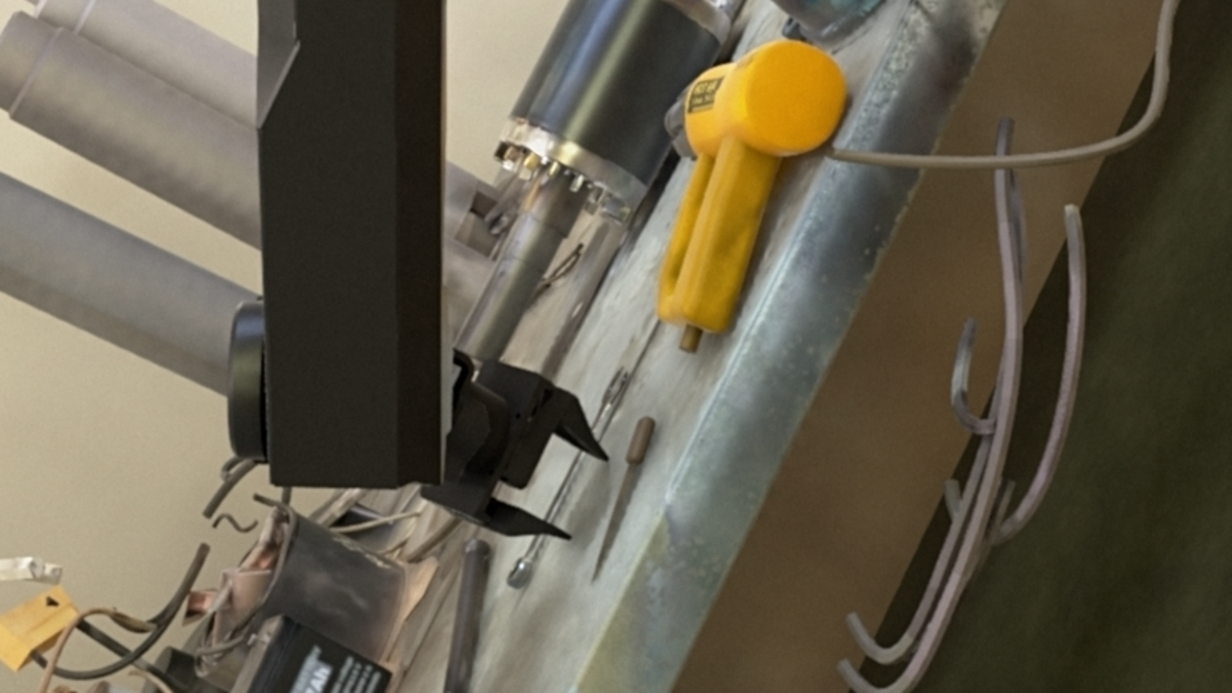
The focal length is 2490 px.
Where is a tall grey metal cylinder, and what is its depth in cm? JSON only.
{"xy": [111, 112], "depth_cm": 207.2}
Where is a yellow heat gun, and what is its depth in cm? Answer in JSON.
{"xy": [741, 145], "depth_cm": 159.8}
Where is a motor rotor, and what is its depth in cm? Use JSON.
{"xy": [609, 104], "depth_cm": 185.6}
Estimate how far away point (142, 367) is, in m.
2.507
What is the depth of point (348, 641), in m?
1.936
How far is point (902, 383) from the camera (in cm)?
271.0
